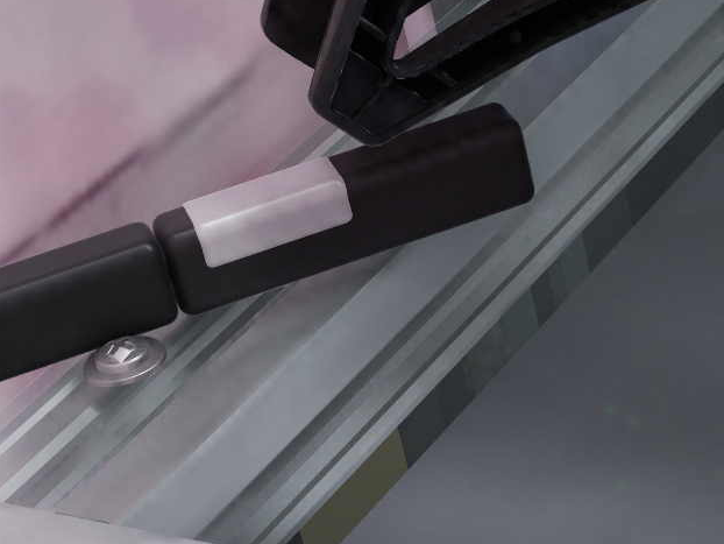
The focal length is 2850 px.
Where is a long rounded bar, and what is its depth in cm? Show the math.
Position in the image: (484, 153)
Edges: (329, 156), (363, 258)
Size in the image = √((363 − 329)² + (258 − 156)²) = 108 px
True size ≈ 1.8 cm
Depth = focal length × true size / size in the image = 2850 × 1.8 / 108 = 47.5 cm
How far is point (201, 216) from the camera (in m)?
0.480
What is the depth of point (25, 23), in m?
0.529
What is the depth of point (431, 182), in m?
0.484
